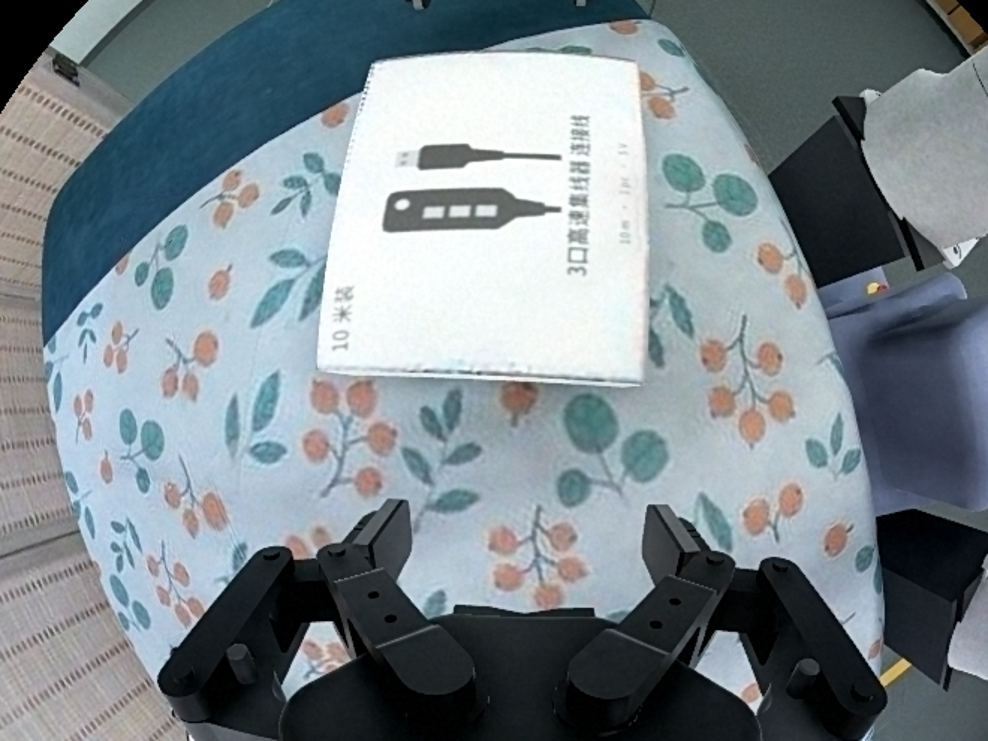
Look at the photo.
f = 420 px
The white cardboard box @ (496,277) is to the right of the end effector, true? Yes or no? no
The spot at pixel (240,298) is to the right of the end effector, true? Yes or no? no
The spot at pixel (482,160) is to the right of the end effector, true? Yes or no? no
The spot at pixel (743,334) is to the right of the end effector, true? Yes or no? yes
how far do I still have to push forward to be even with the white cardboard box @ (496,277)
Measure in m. For the fingertips to be even with the white cardboard box @ (496,277), the arm must advance 0.062 meters.
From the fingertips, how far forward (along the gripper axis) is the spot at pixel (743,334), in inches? The forward offset of the spot at pixel (743,334) from the gripper's fingertips along the gripper's pointing direction is 4.2 inches.
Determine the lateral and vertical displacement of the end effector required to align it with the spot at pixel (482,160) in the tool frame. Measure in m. To line the gripper up with the spot at pixel (482,160) in its own frame, it should move 0.024 meters to the left and 0.160 meters up.
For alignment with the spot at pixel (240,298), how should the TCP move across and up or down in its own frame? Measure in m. Aligning the claw with the spot at pixel (240,298) in gripper coordinates takes 0.206 meters to the left and 0.102 meters up.
